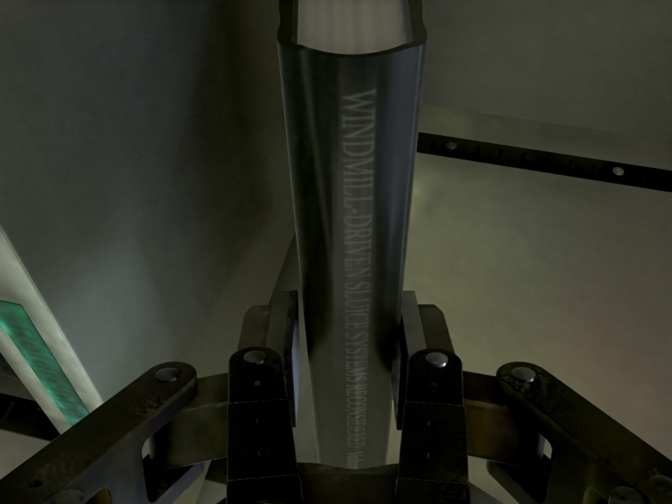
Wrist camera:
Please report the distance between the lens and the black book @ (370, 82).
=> ~0.12 m
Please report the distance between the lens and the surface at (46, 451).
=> ~0.14 m
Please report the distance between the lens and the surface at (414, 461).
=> ~0.13 m
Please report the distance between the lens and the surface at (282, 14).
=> ~0.12 m
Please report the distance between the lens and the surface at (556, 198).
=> ~0.43 m
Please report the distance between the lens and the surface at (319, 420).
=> ~0.22 m
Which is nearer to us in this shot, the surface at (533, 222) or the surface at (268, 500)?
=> The surface at (268, 500)
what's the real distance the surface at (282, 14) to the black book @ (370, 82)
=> ~0.02 m
